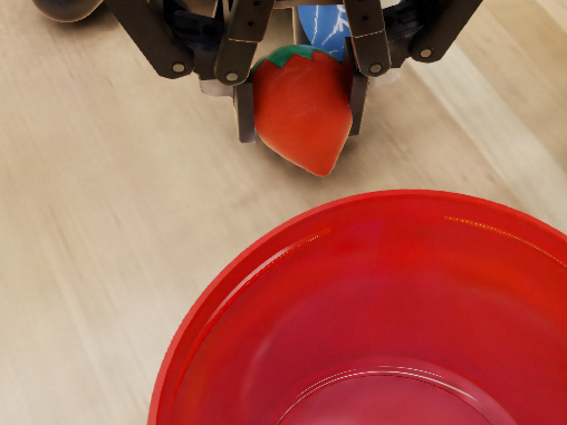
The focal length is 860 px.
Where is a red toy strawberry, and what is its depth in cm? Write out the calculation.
Position in the image: (291, 103)
Edge pixels: (298, 44), (306, 170)
Size in the image = √((306 - 298)² + (170 - 44)²) = 126 px
Physical size ≈ 4.8 cm
Depth = focal length × physical size / size in the image = 860 × 4.8 / 126 = 32.8 cm
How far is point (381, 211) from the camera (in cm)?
25.1
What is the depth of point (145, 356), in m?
0.298
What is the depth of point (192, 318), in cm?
22.0
